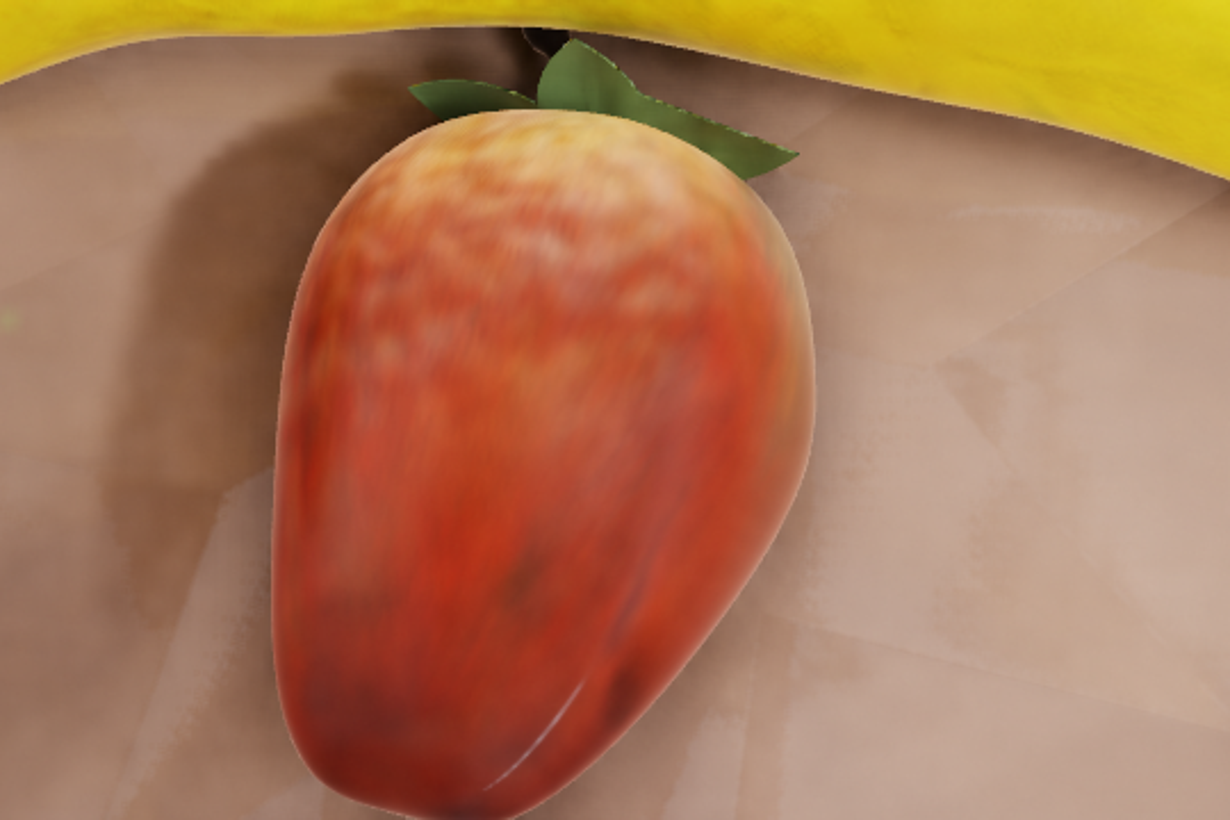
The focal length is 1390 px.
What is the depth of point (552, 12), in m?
0.146
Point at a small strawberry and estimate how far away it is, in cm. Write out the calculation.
Pixel: (468, 383)
Endpoints: (289, 324), (753, 572)
Apparent span = sqrt((753 - 289)^2 + (572 - 324)^2) = 526 px
Real span: about 4.8 cm
Depth = focal length * real span / apparent span = 1390 * 4.8 / 526 = 12.7 cm
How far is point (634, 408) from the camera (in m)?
0.117
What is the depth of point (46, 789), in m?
0.142
